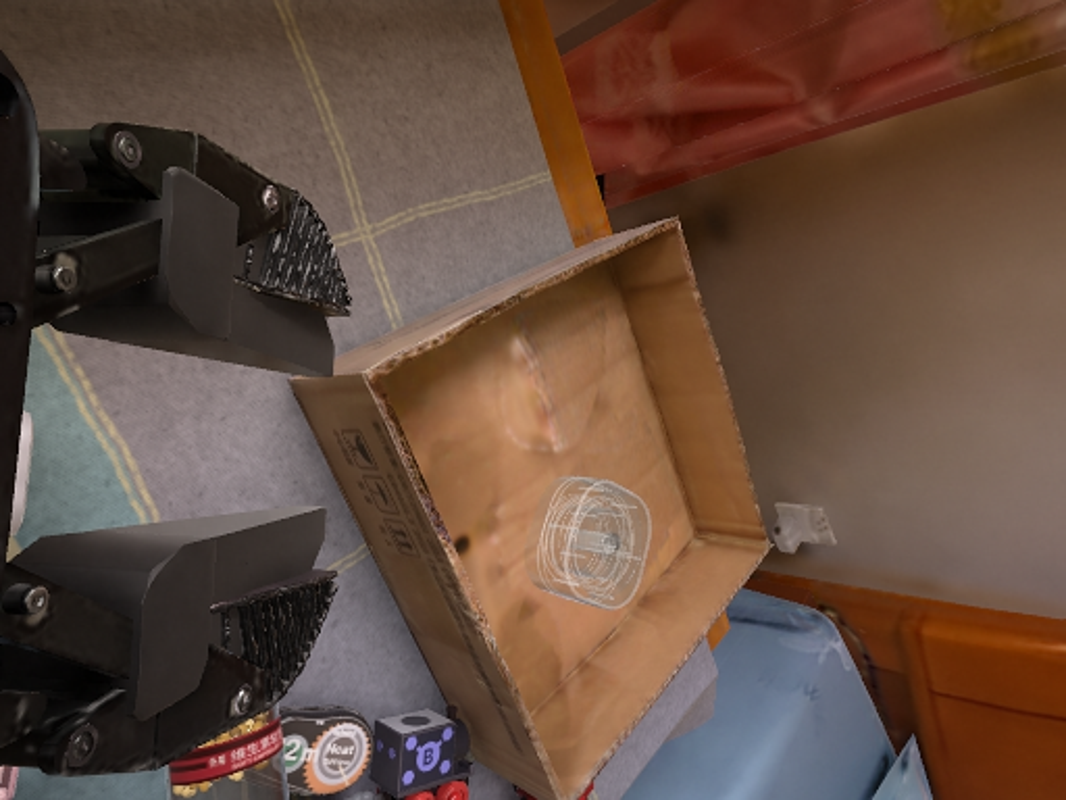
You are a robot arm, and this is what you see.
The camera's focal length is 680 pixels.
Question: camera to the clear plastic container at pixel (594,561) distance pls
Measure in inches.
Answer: 15.8 in.

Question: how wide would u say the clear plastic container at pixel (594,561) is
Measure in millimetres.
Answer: 78 mm.

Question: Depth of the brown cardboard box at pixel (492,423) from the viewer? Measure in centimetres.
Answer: 39.6 cm.

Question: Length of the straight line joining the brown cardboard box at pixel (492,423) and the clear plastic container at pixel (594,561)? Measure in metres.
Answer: 0.100 m.

